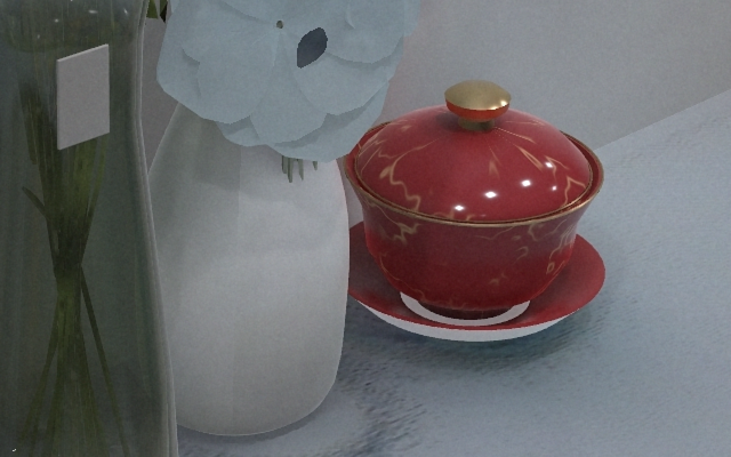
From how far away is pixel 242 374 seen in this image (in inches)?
44.76

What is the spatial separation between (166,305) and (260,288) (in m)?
0.039

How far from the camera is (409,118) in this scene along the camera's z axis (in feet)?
4.066

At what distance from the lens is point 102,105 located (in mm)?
998

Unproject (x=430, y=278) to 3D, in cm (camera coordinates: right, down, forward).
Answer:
(2.7, 2.1, 121.1)

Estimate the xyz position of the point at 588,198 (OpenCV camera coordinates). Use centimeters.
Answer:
(9.2, -1.3, 121.1)

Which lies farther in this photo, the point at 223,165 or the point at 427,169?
the point at 427,169

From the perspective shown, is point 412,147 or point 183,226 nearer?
point 183,226

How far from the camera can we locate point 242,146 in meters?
1.108

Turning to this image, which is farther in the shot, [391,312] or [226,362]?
[391,312]

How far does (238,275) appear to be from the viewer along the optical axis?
111.7cm

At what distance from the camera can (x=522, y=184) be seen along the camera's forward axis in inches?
47.13

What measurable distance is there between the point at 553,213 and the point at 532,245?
0.016m

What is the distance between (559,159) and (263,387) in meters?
0.167

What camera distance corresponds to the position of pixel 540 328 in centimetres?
122.1

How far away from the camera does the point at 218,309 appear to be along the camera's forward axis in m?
1.123
